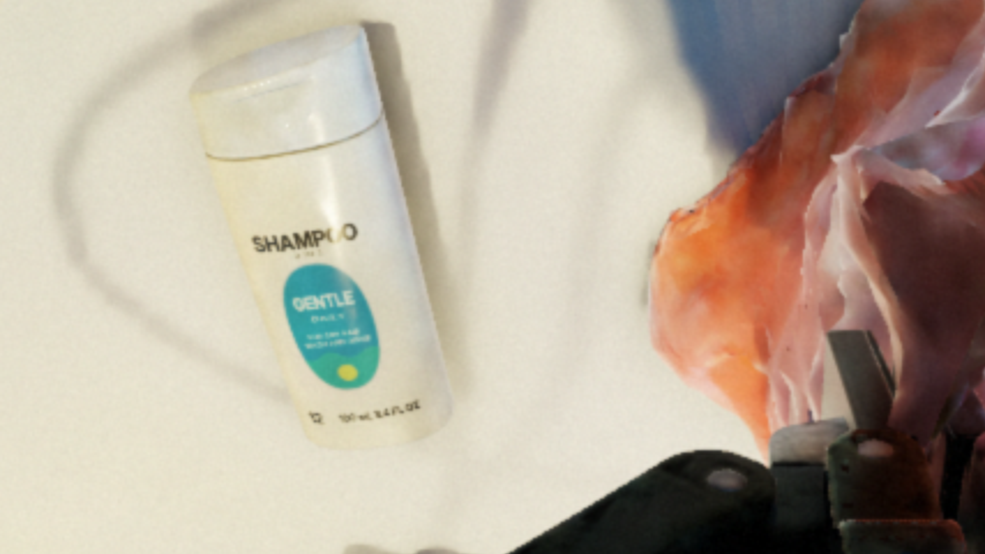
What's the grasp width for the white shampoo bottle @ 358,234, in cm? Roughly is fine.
4
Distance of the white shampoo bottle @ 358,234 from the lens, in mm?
261
